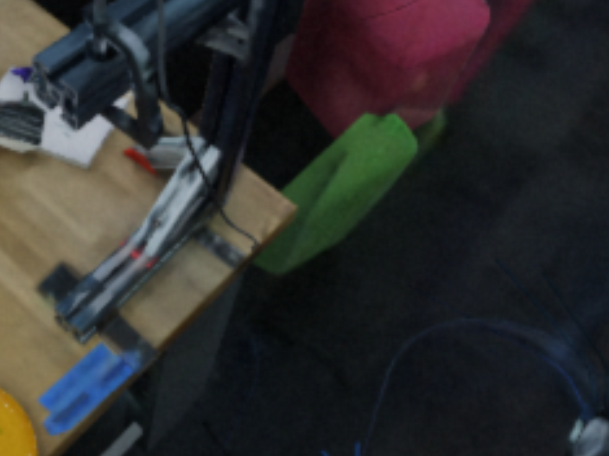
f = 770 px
Query: If I'm looking through this camera, how far away is the point at (89,138)? No need to be exact. Answer in a sentence.
Result: The camera is 0.97 m from the point at (89,138).
Query: Tell me the distance from the camera to the point at (50,146). No need to be exact. Tell me briefly.
Result: Close to 0.95 m.
Query: So how far away from us is the point at (32,141) in this picture? No need to be exact. Tell me briefly.
Result: Roughly 0.95 m.
Query: I'd like the distance from the camera to the point at (63,151). No need to be exact. Tell me briefly.
Result: 0.95 m from the camera.
Query: How far apart are the point at (32,141) and the point at (50,146) in real space, point to point? No need to be exact. Answer in a sentence.
Result: They're about 0.03 m apart.
Query: Give an estimate of the distance between the point at (89,138) and the point at (63,151). No need to be exact. Answer in a sentence.
Result: They're about 0.04 m apart.
